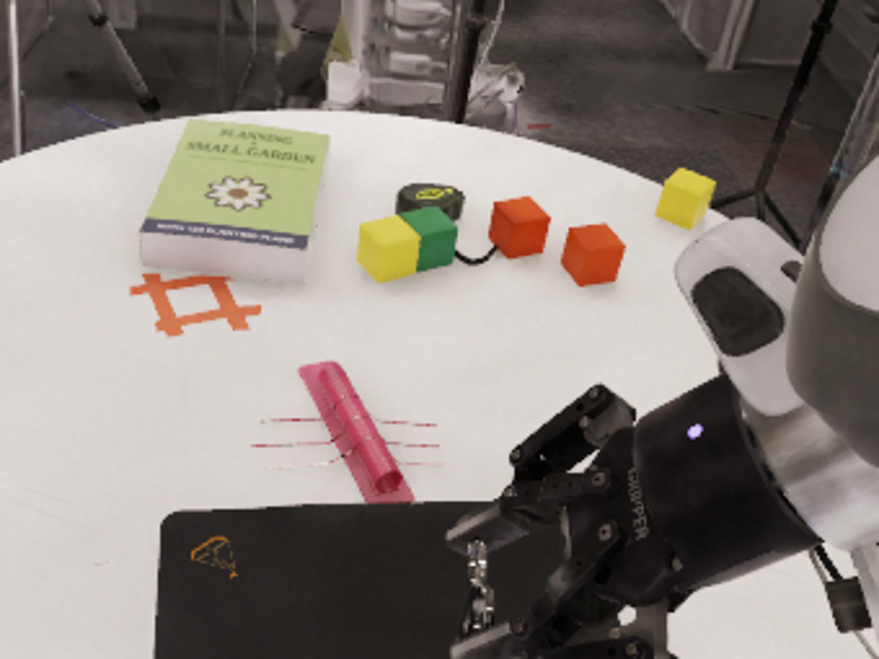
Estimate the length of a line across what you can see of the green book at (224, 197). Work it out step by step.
Physical size ≈ 18.2 cm
Edge pixels: (157, 190), (320, 209)
Size in pixels = sqrt((320 - 157)^2 + (209 - 190)^2) = 164 px
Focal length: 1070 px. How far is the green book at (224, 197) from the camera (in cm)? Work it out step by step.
Depth = focal length * physical size / size in pixels = 1070 * 18.2 / 164 = 118.7 cm
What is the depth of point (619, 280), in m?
1.234
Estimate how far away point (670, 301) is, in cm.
121.4
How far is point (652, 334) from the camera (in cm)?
116.4
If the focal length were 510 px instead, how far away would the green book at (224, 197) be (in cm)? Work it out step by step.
Depth = focal length * physical size / size in pixels = 510 * 18.2 / 164 = 56.6 cm
